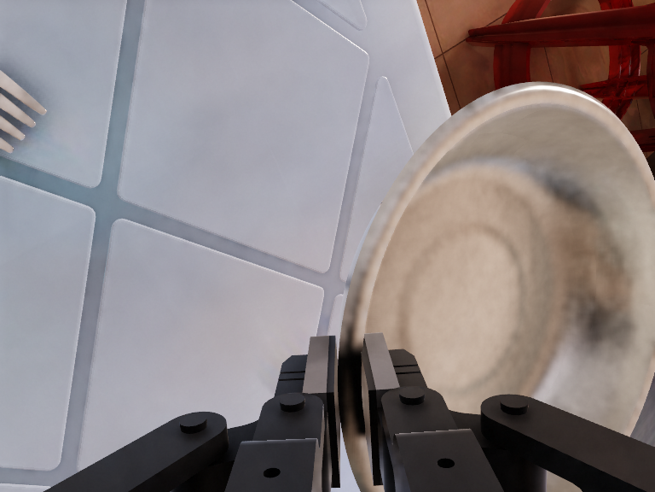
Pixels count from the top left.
- left/right shift for the metal fork near (22,97) (m): 0.10 left
- the metal fork near (22,97) vertical misalignment, end effector frame (m): 0.07 up
